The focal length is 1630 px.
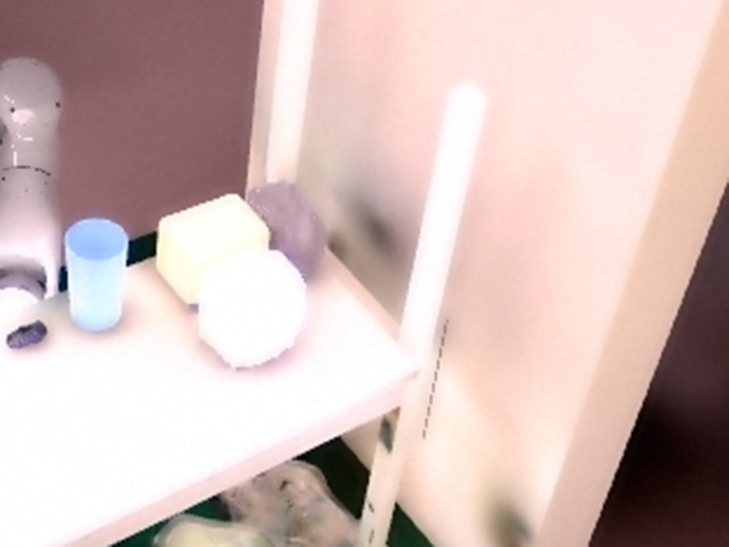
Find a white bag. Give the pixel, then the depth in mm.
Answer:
(239, 319), 1886 mm

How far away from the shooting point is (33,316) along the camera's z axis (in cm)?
197.4

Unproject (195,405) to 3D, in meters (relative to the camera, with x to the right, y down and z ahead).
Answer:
(-0.198, 0.154, 1.907)

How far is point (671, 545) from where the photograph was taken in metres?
3.322

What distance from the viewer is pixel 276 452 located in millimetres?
1940

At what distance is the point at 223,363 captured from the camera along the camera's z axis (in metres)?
1.959

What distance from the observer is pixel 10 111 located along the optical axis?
2278 mm

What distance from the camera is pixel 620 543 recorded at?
331.0cm

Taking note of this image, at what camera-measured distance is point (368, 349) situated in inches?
78.94

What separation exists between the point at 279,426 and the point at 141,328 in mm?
219

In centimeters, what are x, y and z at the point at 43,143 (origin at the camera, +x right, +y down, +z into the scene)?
(-44.3, -17.8, 228.7)

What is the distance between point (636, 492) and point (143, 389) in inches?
68.74

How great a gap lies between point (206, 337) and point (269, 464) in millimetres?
168

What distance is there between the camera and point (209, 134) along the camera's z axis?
4051 mm

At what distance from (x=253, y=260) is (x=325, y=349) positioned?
0.157 metres
